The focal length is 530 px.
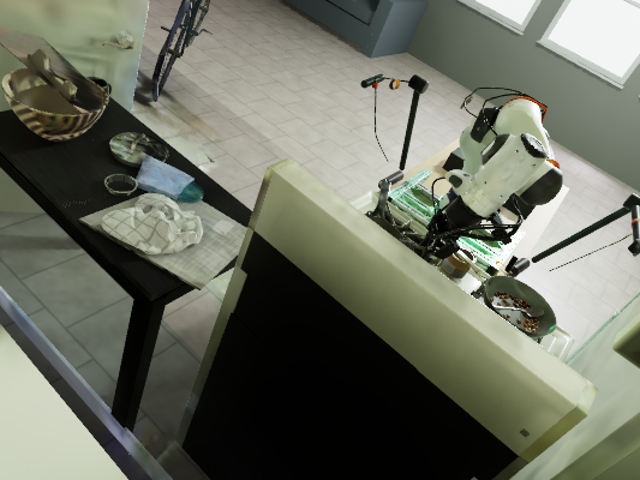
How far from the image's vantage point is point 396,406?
1160mm

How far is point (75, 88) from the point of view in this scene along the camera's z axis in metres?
1.544

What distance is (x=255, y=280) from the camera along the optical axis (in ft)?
4.258

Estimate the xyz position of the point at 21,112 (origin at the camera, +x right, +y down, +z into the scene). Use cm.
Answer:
(-86.0, -36.8, 150.1)

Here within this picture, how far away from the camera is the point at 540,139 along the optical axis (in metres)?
1.313

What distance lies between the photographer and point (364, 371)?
118.2 centimetres

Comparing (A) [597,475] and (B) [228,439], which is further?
(B) [228,439]

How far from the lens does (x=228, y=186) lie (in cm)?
308.9

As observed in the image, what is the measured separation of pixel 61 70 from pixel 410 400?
1.462 meters

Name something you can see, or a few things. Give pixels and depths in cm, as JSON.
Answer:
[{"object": "grey frying pan", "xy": [546, 325], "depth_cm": 144.4}, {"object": "blue cloth", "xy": [156, 173], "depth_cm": 167.7}, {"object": "checkered cloth", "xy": [174, 235], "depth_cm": 146.7}, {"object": "round shallow disc", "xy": [132, 143], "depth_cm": 170.8}]

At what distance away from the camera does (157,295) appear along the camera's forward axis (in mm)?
1360

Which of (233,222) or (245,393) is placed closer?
(245,393)

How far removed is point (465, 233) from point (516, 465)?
18.39 inches

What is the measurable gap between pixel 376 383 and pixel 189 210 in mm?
803

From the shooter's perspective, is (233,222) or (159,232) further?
(233,222)

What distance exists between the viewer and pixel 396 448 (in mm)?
1205

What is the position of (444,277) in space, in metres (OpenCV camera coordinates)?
(0.246, 0.075, 1.058)

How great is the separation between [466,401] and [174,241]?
0.860m
